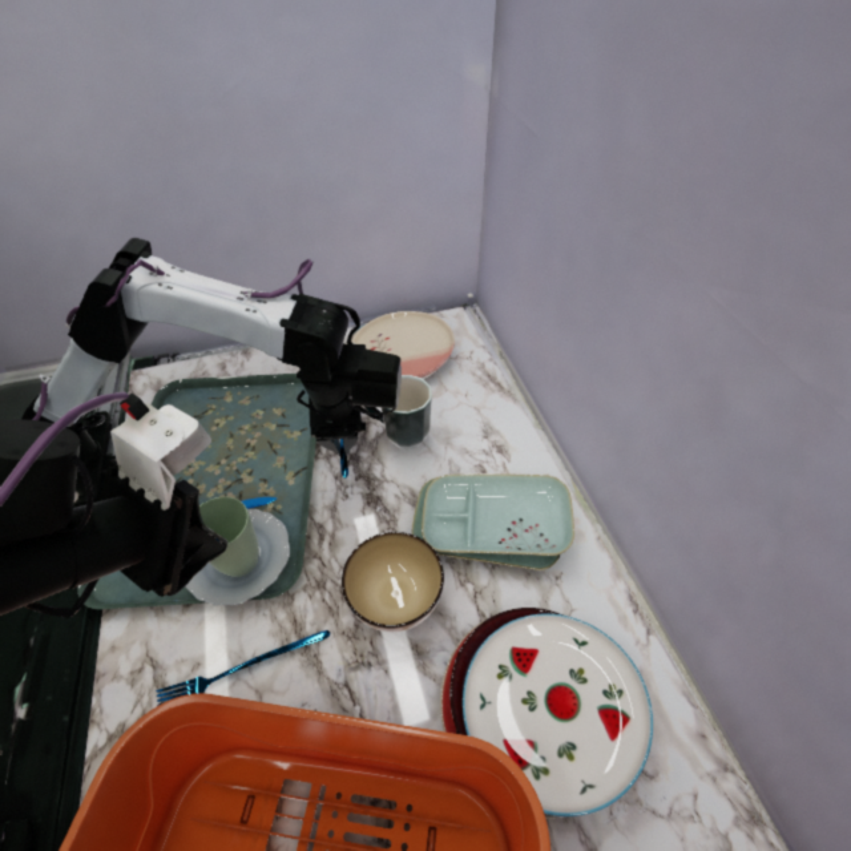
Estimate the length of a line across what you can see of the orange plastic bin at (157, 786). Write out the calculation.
Actual size ≈ 36.5 cm
Edges: (97, 771), (523, 771)
Apparent size = 523 - 97 = 426 px
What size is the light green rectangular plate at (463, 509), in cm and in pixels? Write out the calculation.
Actual size ≈ 21.7 cm
Edges: (423, 511), (573, 516)
Apparent size = √((573 - 423)² + (516 - 511)²) = 150 px
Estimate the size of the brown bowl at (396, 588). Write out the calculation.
Actual size ≈ 13.1 cm
Edges: (342, 581), (443, 581)
Apparent size = 443 - 342 = 101 px
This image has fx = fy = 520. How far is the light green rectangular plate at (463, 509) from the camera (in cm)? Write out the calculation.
Distance from the camera = focal length × actual size / apparent size = 520 × 21.7 / 150 = 75.2 cm
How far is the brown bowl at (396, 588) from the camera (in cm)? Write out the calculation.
Distance from the camera = focal length × actual size / apparent size = 520 × 13.1 / 101 = 67.4 cm
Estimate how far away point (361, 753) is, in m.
0.532
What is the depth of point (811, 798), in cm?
50.0
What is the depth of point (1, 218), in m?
0.848
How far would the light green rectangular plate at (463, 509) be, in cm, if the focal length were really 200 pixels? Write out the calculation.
Distance from the camera = focal length × actual size / apparent size = 200 × 21.7 / 150 = 28.9 cm
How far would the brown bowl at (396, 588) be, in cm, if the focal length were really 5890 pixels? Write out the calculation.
Distance from the camera = focal length × actual size / apparent size = 5890 × 13.1 / 101 = 764.0 cm
